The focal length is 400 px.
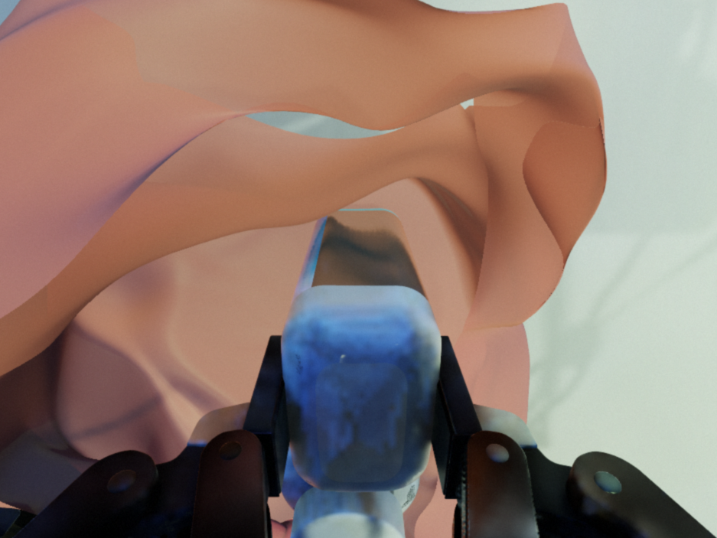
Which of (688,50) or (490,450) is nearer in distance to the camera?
(490,450)

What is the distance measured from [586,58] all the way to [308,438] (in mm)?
172

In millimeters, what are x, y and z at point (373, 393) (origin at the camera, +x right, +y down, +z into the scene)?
(3, 30, 95)

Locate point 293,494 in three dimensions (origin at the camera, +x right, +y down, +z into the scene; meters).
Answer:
(-0.025, 0.086, 0.152)

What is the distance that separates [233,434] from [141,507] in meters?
0.019

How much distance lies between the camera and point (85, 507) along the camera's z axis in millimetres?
68

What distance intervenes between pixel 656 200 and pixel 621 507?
0.533ft

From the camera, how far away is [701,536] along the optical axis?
6.4 cm

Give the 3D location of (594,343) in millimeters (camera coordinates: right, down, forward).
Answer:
(127, 40, 217)

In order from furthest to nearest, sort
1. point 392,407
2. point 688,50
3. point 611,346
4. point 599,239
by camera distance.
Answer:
1. point 611,346
2. point 599,239
3. point 688,50
4. point 392,407

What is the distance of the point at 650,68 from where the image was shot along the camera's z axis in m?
0.160

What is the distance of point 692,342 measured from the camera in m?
0.217

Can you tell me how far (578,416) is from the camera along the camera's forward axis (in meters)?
0.241

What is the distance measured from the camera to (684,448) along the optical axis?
0.828 feet

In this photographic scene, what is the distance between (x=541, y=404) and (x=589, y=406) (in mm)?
29

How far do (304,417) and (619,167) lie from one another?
170 millimetres

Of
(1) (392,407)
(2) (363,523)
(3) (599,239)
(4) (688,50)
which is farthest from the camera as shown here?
(3) (599,239)

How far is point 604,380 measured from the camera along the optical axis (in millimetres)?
229

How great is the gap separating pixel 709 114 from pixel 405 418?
0.181m

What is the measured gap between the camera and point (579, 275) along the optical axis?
20.0cm

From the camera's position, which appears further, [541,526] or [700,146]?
[700,146]

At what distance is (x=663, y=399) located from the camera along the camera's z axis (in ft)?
0.771

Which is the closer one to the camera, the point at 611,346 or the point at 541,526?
the point at 541,526
